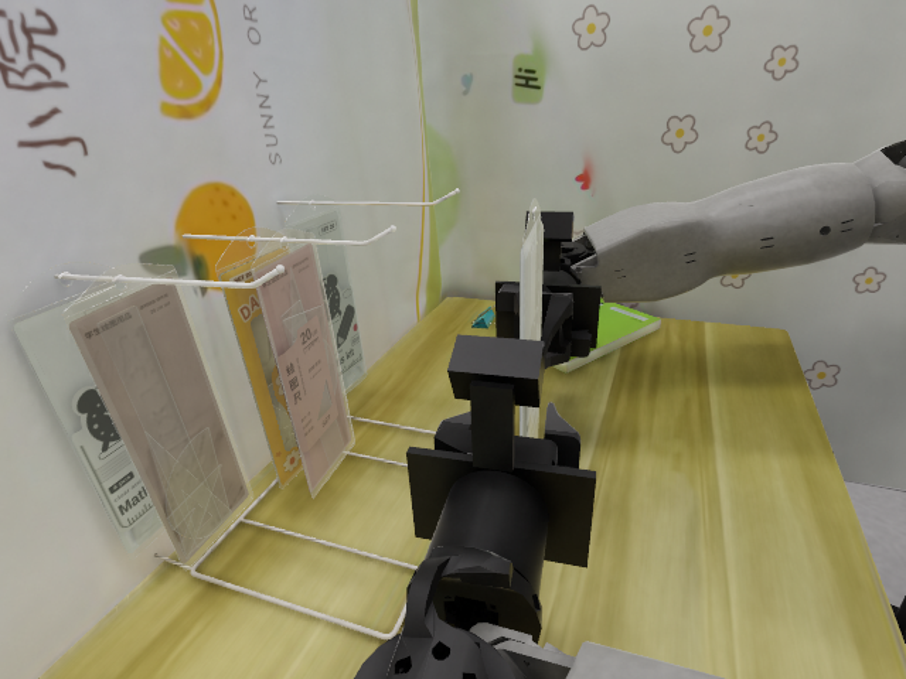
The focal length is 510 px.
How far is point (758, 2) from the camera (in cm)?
67.0
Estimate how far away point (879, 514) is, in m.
1.392
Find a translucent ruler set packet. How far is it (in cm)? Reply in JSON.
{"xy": [159, 372], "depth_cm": 36.4}
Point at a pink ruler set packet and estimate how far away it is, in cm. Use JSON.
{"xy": [323, 446], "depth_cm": 47.7}
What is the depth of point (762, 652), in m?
0.375
